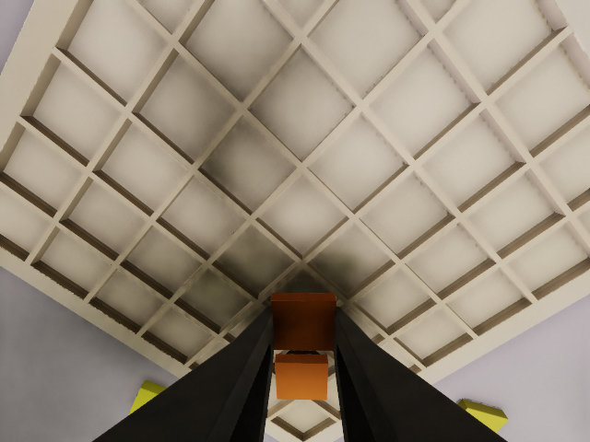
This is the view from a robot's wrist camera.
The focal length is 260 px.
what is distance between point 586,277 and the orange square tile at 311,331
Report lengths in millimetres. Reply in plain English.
Somewhere around 117 mm.
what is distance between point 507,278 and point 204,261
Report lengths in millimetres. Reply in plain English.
Somewhere around 134 mm.
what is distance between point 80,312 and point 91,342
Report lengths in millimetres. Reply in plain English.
Somewhere around 28 mm.
